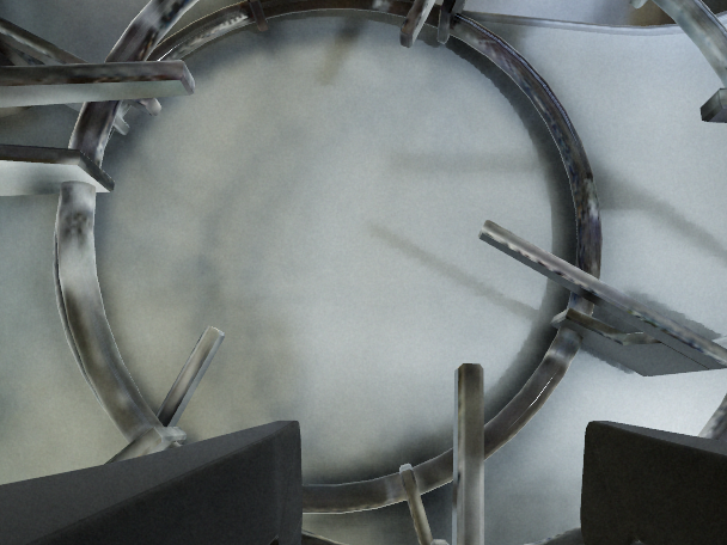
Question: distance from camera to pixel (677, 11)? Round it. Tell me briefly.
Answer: That's 5 inches.

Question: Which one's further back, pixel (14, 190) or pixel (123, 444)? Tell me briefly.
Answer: It's pixel (123, 444).

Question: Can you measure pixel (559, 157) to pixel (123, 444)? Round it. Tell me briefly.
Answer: I'd say 6 inches.

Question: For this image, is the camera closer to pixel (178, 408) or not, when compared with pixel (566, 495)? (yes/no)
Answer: Yes.

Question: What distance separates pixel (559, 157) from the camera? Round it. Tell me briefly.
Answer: It's 7 inches away.

